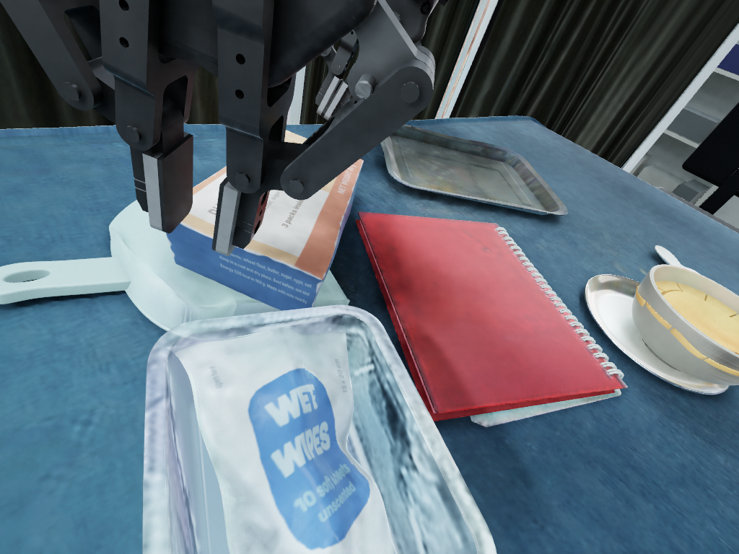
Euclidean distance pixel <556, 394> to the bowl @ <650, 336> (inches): 5
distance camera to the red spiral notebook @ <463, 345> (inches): 11
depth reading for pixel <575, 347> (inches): 12
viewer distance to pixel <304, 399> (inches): 6
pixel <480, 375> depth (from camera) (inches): 10
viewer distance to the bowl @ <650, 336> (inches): 12
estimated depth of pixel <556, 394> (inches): 10
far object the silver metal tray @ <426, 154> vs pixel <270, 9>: silver metal tray @ <426, 154>
